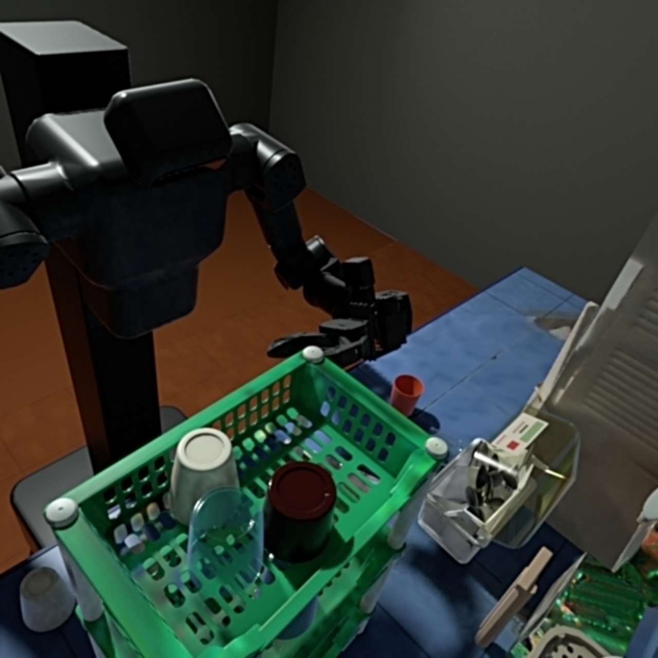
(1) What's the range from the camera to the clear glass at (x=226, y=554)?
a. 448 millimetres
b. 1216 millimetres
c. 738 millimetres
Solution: a. 448 millimetres
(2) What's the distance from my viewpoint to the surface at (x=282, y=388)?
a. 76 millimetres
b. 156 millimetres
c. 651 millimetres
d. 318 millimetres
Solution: c. 651 millimetres
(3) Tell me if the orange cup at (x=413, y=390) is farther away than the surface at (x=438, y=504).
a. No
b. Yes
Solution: b. Yes
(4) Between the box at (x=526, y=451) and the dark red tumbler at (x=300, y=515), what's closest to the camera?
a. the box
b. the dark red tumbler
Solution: b. the dark red tumbler
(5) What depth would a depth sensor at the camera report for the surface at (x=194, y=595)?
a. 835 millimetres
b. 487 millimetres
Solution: b. 487 millimetres
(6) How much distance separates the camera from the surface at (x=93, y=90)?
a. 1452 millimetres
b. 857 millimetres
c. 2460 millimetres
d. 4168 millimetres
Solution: b. 857 millimetres
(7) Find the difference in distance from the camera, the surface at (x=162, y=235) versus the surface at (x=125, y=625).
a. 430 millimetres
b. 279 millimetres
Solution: a. 430 millimetres
